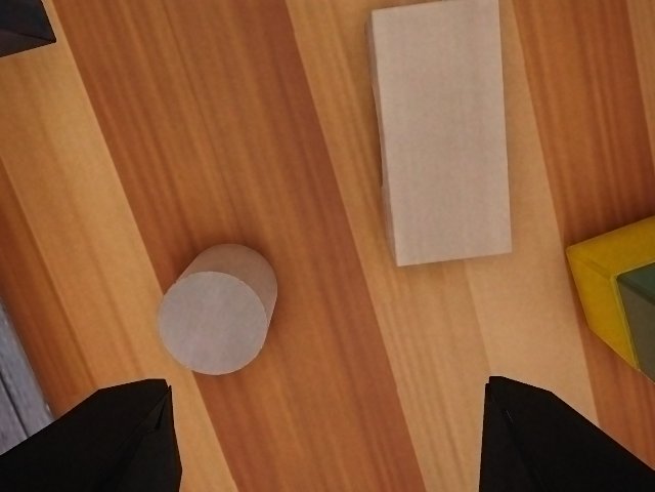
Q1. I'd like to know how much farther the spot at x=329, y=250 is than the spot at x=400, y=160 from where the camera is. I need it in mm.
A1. 35 millimeters.

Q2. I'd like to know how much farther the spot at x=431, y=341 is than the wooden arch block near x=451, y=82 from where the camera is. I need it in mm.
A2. 46 millimeters.

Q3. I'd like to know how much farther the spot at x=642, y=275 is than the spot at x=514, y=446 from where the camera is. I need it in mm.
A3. 61 millimeters.

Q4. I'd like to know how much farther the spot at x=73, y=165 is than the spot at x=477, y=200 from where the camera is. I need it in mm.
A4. 27 millimeters.

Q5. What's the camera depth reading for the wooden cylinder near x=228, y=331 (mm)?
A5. 150 millimeters.

